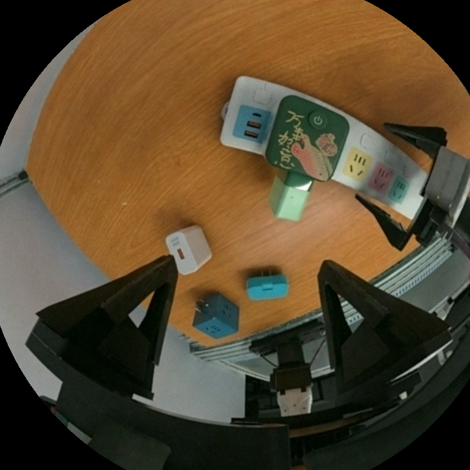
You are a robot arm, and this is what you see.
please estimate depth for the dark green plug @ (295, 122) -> 106 millimeters
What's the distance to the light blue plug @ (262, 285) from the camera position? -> 262 millimeters
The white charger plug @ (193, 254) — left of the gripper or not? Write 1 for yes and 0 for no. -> 1
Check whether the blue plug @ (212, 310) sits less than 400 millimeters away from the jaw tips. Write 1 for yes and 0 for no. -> 1
